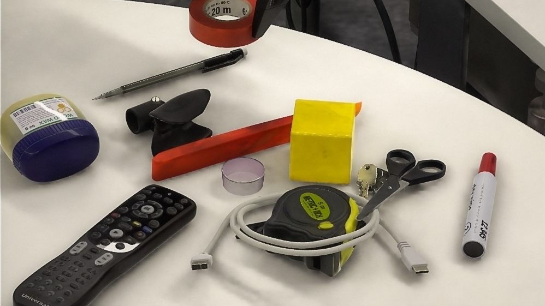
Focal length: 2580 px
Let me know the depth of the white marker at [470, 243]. 2.03m
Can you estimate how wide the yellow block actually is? 0.05m
